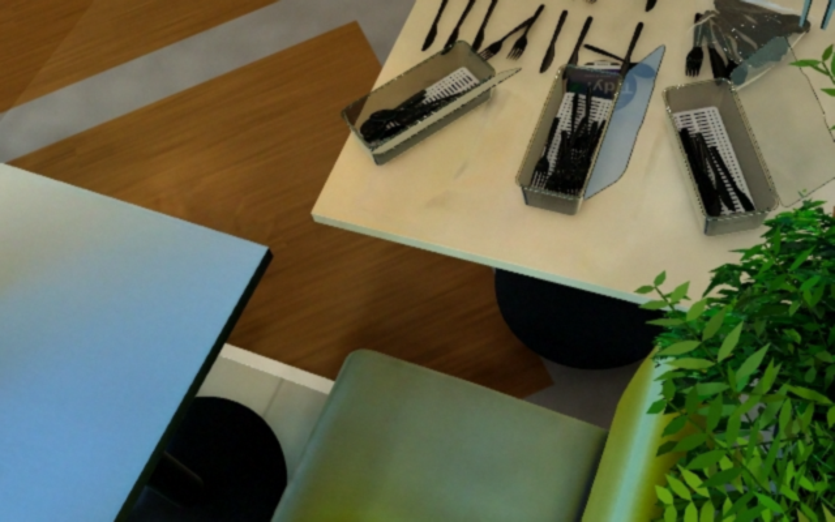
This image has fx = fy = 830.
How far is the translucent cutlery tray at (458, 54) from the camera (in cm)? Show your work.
Real size ≈ 27.1 cm
Edges: (356, 141), (487, 62)
Size in the image = sqrt((487 - 356)^2 + (141 - 62)^2) = 153 px
Distance = focal length * real size / size in the image = 830 * 27.1 / 153 = 147.0 cm
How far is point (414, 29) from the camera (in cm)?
159.2
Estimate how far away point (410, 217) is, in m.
1.378
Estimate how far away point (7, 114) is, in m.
2.701
